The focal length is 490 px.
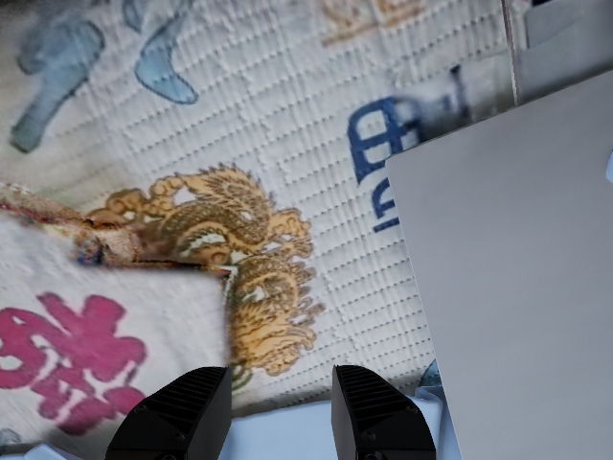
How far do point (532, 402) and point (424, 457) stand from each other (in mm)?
228

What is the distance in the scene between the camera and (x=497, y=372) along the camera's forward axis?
0.306 metres

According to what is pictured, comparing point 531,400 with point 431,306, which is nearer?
point 431,306

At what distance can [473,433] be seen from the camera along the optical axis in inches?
13.03

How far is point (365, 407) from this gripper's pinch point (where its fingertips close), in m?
0.052

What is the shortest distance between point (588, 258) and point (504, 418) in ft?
0.411

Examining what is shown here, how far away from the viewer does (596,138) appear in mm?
237

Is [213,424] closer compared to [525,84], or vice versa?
[213,424]

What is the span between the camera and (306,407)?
0.323 metres

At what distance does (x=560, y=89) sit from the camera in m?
0.226

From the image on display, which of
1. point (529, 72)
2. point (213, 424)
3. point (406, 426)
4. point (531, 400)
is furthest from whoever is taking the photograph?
point (531, 400)

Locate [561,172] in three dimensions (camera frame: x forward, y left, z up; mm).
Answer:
(244, -127, 29)

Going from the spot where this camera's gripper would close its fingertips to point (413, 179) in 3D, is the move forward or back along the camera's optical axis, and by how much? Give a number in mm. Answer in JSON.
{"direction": "forward", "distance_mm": 44}

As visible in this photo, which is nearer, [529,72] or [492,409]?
[529,72]

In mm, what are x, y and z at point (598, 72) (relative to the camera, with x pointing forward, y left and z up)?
(228, -135, 73)

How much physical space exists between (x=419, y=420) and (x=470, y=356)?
0.164 meters

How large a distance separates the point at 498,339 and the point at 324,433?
0.134 meters

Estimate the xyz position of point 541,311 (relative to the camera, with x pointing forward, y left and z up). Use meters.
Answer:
(0.285, -0.137, -0.048)

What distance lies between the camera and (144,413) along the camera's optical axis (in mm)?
153

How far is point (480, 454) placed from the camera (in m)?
0.341

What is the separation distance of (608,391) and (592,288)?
8.8cm

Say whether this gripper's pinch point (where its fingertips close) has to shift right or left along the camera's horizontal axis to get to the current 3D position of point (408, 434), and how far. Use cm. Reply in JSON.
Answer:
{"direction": "right", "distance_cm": 3.9}

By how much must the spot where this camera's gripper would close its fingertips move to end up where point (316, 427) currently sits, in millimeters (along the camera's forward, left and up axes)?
(135, -17, -71)

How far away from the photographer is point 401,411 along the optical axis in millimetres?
154

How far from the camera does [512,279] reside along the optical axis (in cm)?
27.3

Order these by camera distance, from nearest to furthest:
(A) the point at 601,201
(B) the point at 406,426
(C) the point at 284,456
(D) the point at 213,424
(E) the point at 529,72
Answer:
(B) the point at 406,426, (D) the point at 213,424, (E) the point at 529,72, (A) the point at 601,201, (C) the point at 284,456

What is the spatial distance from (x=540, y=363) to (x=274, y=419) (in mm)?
173
